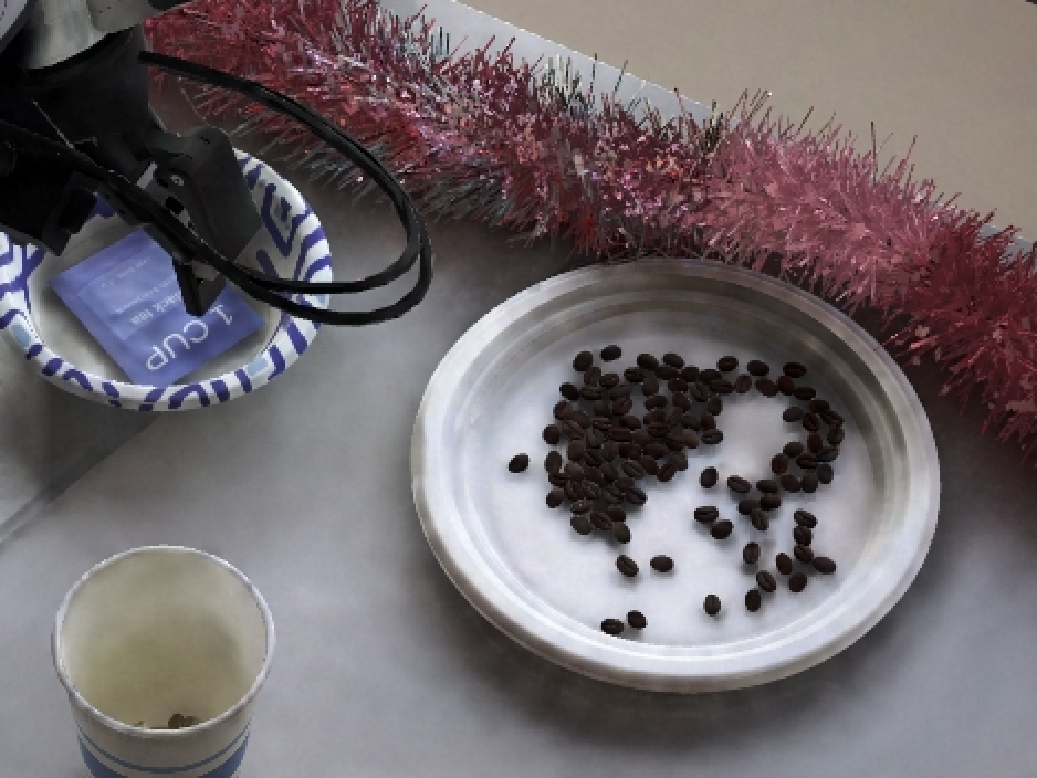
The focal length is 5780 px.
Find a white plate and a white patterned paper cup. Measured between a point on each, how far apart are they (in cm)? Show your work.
White plate: pixel (677, 648), depth ≈ 238.8 cm
White patterned paper cup: pixel (206, 646), depth ≈ 232.9 cm
Offset in the image plane ≈ 19.5 cm
Depth offset = 238.8 - 232.9 = 5.9 cm
Straight-line distance = √(offset in the image plane² + depth offset²) = √(19.5² + 5.9²) = 20.4 cm
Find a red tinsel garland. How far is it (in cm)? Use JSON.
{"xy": [480, 118], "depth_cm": 251.9}
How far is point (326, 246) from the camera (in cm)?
248.8
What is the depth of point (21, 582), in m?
2.423
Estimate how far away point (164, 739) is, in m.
2.250
